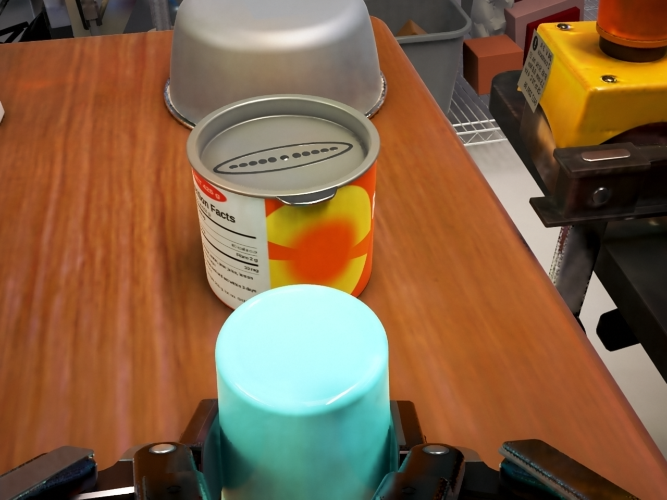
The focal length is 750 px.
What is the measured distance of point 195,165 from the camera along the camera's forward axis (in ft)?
0.799

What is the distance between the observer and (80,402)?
24.1 cm

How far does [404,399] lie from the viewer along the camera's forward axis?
0.794ft

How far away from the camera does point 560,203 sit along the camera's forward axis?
0.968ft

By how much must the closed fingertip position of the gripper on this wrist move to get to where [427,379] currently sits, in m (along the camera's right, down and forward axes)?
(0.038, -0.007, 0.045)

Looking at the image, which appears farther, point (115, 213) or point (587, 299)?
point (587, 299)

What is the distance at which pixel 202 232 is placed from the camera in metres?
0.265

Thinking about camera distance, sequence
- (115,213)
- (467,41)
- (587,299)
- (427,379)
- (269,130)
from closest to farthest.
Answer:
(427,379) → (269,130) → (115,213) → (587,299) → (467,41)

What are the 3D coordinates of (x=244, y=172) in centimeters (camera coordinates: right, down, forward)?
(-3.0, -2.6, 25.4)

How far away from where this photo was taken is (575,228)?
303mm

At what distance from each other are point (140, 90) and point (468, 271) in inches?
8.37

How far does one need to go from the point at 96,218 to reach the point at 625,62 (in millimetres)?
232

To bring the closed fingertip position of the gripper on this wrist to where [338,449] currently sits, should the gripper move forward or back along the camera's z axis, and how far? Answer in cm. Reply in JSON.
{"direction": "back", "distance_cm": 3.8}

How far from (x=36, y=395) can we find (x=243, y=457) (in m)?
0.103

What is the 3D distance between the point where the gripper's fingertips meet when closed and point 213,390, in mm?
52

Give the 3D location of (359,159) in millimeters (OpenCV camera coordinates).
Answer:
(9, -31, 260)

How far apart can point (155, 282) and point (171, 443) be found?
0.133m

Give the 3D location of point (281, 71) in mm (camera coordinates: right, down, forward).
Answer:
(-24, -82, 344)

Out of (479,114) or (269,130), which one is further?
(479,114)

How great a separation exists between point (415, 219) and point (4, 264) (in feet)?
0.541

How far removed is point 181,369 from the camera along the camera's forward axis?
0.252 metres

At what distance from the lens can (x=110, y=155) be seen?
353 millimetres

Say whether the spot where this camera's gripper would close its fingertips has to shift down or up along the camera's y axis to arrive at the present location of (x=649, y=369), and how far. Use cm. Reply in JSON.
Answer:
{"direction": "down", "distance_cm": 14.9}

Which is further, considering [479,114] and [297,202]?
[479,114]

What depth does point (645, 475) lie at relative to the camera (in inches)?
8.69

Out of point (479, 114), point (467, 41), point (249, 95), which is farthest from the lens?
point (479, 114)
